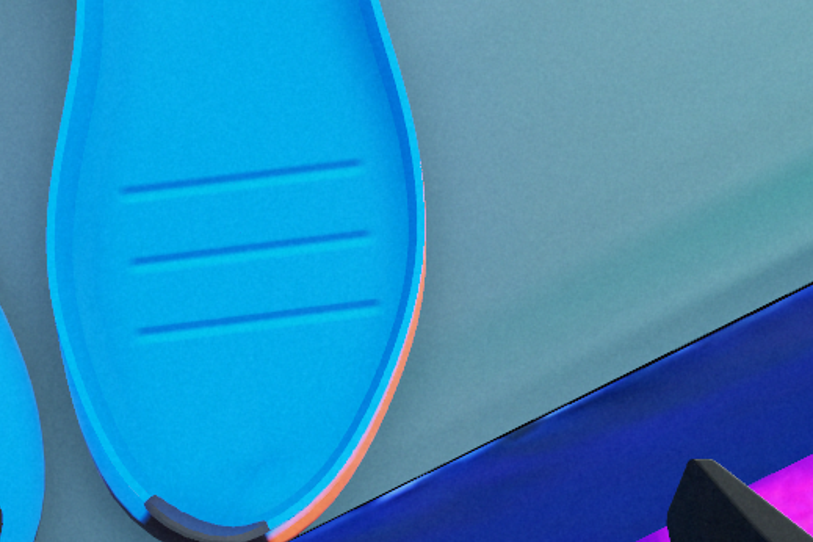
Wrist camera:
The left-right offset of the blue shoe sole at (x=171, y=138) with respect to the end effector is 41 millimeters left.
Along the tool axis, the blue shoe sole at (x=171, y=138) sits beyond the tool tip by 101 millimeters.
The remaining forward travel before the fingers are even with point (x=398, y=80) is 102 millimeters.
Laterally, point (x=398, y=80) lies away from the gripper tips by 13 millimeters right.
